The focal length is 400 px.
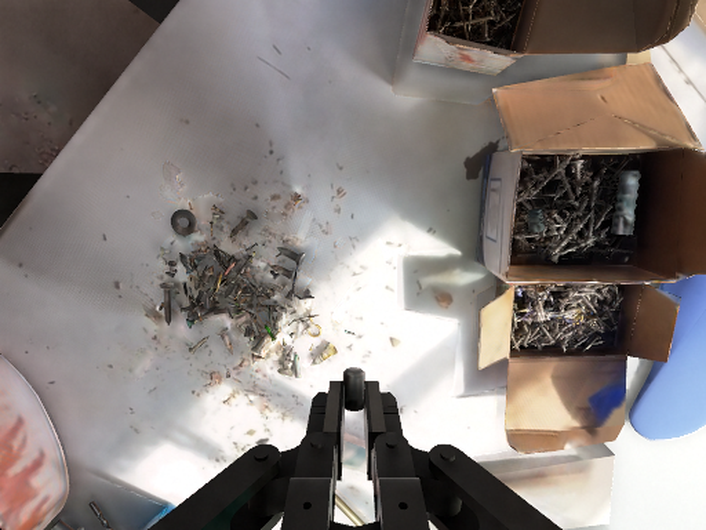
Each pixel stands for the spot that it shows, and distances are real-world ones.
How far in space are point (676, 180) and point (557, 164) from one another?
6.6 cm

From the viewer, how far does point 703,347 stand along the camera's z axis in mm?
304

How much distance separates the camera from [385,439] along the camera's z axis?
0.455 feet

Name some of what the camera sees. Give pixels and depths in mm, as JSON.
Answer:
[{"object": "small cylinder", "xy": [352, 381], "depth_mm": 176}]

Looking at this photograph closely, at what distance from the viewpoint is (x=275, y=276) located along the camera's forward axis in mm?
313

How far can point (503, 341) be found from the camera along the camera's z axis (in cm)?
28.3

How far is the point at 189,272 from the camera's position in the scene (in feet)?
1.022

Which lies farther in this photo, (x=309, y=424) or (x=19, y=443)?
(x=19, y=443)

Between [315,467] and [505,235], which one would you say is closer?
[315,467]

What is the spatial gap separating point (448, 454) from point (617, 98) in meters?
0.250

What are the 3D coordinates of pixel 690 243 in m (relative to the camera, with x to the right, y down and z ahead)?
(0.202, -0.013, 0.240)

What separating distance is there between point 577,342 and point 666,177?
122 millimetres

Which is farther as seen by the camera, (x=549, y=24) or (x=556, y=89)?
(x=556, y=89)

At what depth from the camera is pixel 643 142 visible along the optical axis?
9.34 inches

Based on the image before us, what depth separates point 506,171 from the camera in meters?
0.258

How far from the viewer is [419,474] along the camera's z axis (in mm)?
132

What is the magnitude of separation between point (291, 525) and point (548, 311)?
252 millimetres

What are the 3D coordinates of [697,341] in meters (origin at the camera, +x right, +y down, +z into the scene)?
(0.261, 0.058, 0.303)
